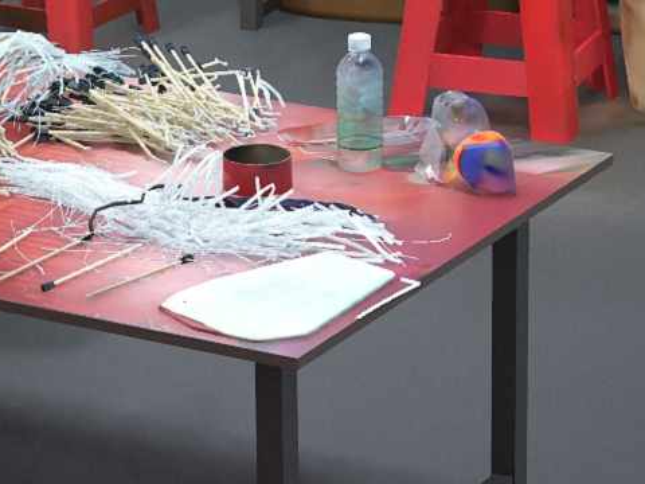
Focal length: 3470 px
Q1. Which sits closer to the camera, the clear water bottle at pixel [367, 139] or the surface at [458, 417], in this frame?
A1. clear water bottle at pixel [367, 139]

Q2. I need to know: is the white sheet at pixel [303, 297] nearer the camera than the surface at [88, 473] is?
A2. Yes.

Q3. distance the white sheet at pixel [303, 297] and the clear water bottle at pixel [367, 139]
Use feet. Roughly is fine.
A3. 2

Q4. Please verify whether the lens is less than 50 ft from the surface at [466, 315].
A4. Yes.

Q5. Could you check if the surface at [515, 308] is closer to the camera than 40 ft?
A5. Yes.

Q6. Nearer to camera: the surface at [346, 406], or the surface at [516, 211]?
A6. surface at [516, 211]

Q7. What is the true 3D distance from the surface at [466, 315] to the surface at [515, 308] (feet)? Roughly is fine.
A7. 4

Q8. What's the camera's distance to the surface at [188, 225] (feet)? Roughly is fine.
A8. 15

